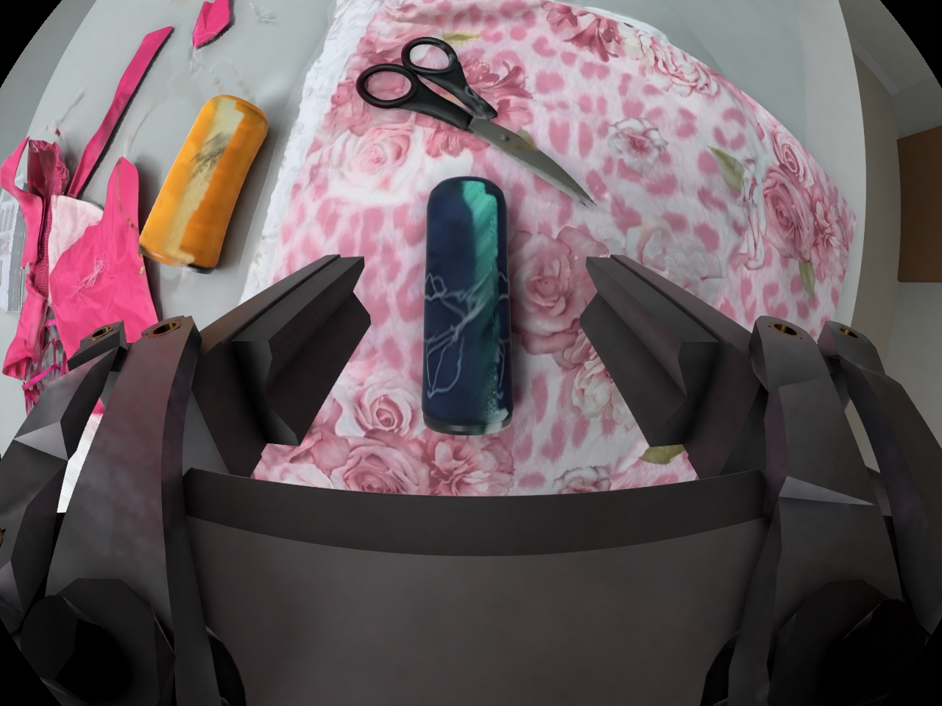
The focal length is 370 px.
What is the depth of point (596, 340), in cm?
9.3
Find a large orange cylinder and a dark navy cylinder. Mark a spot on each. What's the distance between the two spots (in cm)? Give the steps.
Large orange cylinder: at (221, 136), depth ≈ 13.2 cm
Dark navy cylinder: at (468, 315), depth ≈ 14.0 cm
Offset across the image ≈ 15.2 cm
Depth offset = 14.0 - 13.2 = 0.8 cm
Straight-line distance = sqrt(offset across the image^2 + depth offset^2) = sqrt(15.2^2 + 0.8^2) = 15.2 cm
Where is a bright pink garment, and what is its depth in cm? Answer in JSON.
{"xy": [71, 240], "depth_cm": 16.8}
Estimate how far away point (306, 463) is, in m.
0.187
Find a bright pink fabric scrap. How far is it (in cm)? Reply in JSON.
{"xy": [219, 15], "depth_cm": 14.6}
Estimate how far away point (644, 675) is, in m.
0.013
